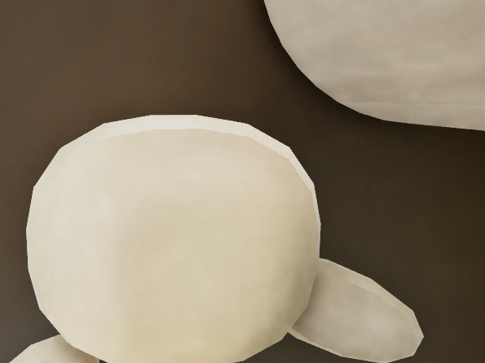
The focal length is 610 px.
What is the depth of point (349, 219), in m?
0.163
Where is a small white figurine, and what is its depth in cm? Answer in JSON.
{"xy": [134, 215], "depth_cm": 8.8}
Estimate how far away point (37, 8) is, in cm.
14.8
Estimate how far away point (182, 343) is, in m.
0.094
